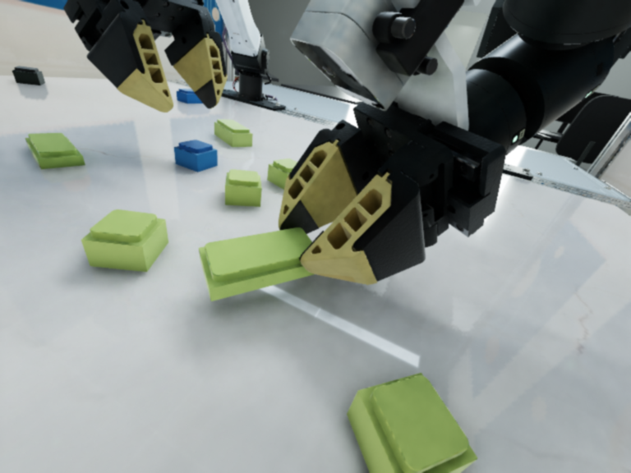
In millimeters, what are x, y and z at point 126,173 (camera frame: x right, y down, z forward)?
(-185, -62, 267)

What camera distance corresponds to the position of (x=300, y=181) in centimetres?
17.0

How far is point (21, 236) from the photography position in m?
0.171

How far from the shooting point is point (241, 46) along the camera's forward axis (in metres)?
0.625

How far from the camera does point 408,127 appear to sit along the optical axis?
133 millimetres

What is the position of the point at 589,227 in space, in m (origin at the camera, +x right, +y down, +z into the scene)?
(0.377, -0.012, 0.375)

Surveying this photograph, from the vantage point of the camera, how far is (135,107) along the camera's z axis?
48.1cm

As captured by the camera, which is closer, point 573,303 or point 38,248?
point 38,248

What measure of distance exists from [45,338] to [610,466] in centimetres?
25.4

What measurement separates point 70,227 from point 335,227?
0.607 ft

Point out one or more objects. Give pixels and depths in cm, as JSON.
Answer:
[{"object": "small black toy brick", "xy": [21, 73], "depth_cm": 47.5}, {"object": "small green toy brick", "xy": [123, 245], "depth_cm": 15.3}, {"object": "long green toy brick", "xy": [53, 144], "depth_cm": 25.9}, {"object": "small blue toy brick", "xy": [191, 157], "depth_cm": 29.2}]

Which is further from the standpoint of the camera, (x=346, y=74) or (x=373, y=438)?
(x=346, y=74)

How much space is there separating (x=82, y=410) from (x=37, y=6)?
2.782ft

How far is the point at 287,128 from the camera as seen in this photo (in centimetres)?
55.9

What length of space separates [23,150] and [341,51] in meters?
0.345

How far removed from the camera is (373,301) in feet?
0.584

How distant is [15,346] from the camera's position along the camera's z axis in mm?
117
